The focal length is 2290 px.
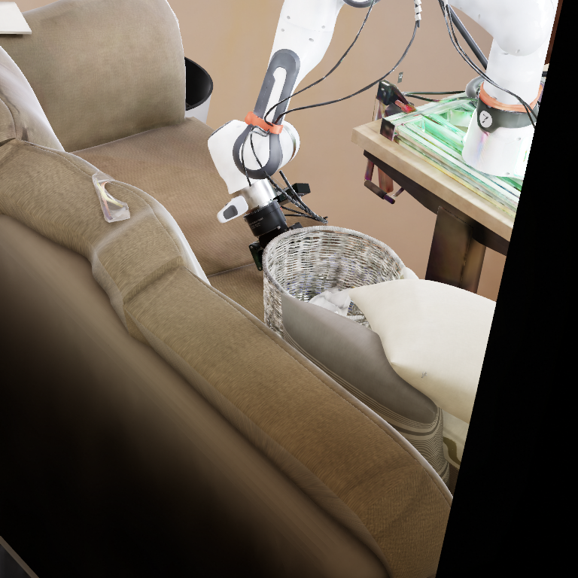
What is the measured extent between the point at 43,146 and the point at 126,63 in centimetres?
87.3

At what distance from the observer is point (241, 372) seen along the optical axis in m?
3.734

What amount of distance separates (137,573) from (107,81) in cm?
141.9

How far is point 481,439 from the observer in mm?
2785

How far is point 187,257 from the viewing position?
157.27 inches

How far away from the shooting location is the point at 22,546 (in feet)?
14.559

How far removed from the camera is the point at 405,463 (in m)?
3.501

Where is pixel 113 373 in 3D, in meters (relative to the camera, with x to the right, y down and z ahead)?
(-0.306, 0.147, 3.989)

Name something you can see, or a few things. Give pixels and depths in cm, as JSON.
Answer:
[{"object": "grey wicker basket", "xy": [275, 286], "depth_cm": 423.1}, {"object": "couch", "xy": [258, 366], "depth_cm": 373.2}]

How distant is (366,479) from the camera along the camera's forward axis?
349.7 centimetres

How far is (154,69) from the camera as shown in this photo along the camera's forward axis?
5.157 m

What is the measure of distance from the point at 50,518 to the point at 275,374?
793 millimetres

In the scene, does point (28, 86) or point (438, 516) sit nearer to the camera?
point (438, 516)

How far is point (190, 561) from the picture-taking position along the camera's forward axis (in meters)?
3.899

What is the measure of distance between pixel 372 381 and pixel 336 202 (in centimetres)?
230.3

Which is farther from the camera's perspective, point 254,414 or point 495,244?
point 495,244

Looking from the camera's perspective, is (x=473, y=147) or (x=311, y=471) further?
(x=473, y=147)

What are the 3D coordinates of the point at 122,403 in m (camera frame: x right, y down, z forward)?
(-0.290, 0.200, 3.985)
